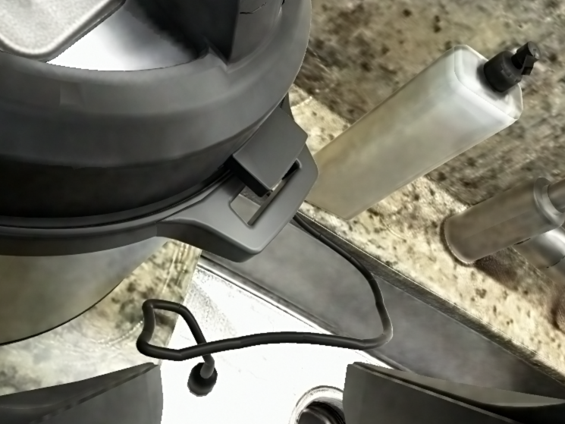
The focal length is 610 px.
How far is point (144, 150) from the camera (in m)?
0.171
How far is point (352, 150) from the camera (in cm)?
46.2
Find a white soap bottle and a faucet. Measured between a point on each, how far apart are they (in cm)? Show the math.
White soap bottle: pixel (464, 95), depth ~ 39.1 cm
Faucet: pixel (510, 216), depth ~ 54.5 cm
Offset across the image ~ 12.4 cm
Depth offset = 54.5 - 39.1 = 15.4 cm
Distance = sqrt(offset across the image**2 + depth offset**2) = sqrt(12.4**2 + 15.4**2) = 19.8 cm
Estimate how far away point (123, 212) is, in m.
0.204
